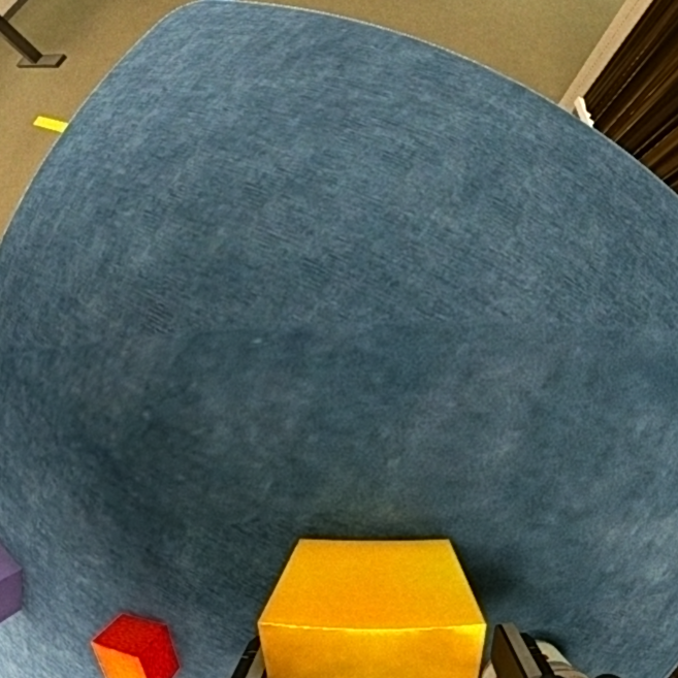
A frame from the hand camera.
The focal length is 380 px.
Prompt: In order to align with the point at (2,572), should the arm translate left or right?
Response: Left

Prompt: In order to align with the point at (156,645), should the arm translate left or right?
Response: Left

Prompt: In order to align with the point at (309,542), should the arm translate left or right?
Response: Left

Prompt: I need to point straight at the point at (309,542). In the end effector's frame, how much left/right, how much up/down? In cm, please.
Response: Left: 3.7cm, up: 3.6cm

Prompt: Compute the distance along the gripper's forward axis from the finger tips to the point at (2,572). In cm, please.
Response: ~1.1cm

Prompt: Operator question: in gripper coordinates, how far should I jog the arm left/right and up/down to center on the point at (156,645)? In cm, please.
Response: Left: 12.8cm, down: 3.5cm

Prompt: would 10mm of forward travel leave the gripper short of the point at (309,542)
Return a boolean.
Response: True

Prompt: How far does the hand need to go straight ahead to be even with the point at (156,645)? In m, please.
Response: ~0.013m

